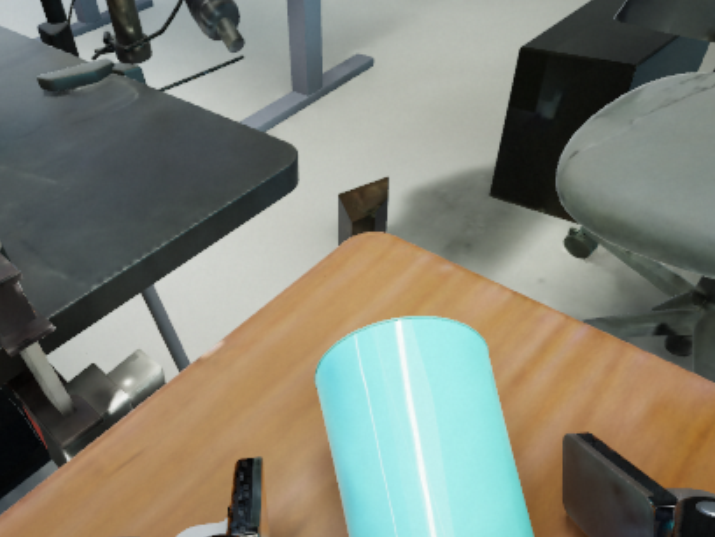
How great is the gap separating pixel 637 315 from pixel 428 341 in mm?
1083

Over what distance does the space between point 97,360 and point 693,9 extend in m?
1.187

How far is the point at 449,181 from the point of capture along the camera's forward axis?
1.665m

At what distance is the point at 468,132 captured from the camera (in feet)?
6.112

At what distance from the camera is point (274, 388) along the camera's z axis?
0.195m

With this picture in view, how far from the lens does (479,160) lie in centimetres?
174.5

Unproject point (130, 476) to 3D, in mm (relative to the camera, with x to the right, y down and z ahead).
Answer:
(-68, 62, 169)

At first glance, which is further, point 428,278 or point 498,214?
point 498,214

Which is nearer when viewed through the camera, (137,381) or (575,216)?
(137,381)

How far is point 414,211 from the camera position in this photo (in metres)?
1.562

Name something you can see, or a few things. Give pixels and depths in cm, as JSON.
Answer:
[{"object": "clamp", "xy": [51, 409], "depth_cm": 23.6}]

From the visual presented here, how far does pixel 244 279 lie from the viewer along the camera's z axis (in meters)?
1.358

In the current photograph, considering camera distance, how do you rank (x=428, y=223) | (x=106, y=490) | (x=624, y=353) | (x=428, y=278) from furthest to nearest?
(x=428, y=223)
(x=428, y=278)
(x=624, y=353)
(x=106, y=490)

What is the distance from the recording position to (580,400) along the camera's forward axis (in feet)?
0.642

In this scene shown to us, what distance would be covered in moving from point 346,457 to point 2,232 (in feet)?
0.737

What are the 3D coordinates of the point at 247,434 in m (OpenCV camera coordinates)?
(-0.034, 0.052, 0.182)

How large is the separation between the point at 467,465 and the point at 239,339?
10.6 centimetres

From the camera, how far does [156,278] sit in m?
0.272
